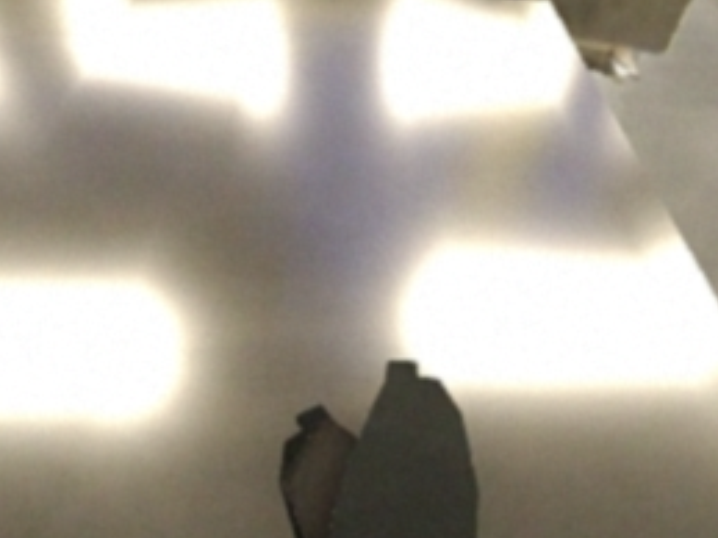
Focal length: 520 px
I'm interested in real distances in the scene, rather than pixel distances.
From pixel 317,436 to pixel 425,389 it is 3.6 centimetres.
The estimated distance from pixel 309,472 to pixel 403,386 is 3.6 centimetres.
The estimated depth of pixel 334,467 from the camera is 15.6 centimetres.
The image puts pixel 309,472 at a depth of 15.5 centimetres.
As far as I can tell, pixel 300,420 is 17.5 centimetres from the camera.
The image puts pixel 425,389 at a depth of 15.6 centimetres.
